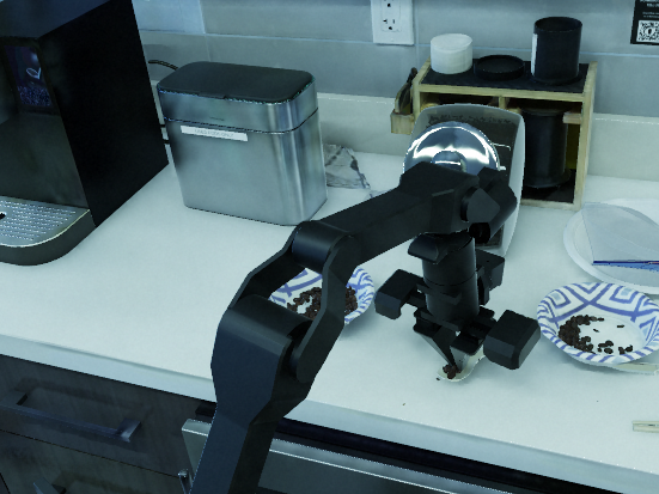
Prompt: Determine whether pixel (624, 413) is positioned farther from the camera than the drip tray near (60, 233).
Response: no

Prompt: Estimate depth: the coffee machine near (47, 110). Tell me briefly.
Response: Approximately 116.2 cm.

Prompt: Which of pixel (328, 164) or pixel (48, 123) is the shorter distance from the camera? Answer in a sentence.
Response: Pixel (48, 123) is in front.

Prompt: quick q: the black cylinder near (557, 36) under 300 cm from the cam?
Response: yes

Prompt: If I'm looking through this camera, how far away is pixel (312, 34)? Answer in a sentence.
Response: Its depth is about 133.1 cm.

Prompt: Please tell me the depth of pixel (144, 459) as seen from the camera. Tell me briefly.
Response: Approximately 114.4 cm.

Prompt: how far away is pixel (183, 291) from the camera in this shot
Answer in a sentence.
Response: It's 111.5 cm away.

